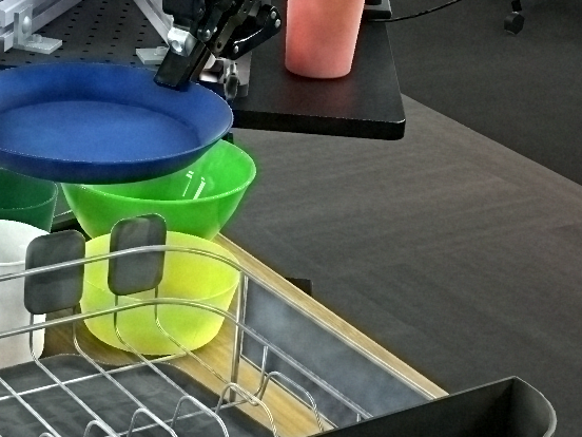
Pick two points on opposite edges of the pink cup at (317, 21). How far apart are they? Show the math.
True size ≈ 7.4 cm
Edges: (286, 19), (359, 24)
Size in pixels = √((359 − 286)² + (24 − 19)²) = 73 px
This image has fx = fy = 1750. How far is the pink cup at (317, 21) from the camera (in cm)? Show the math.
Depth = focal length × true size / size in pixels = 1750 × 7.4 / 73 = 177.4 cm
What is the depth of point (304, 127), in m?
1.680
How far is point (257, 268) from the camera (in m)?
1.359
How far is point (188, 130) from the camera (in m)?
1.160
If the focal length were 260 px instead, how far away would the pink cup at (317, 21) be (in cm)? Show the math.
Depth = focal length × true size / size in pixels = 260 × 7.4 / 73 = 26.4 cm
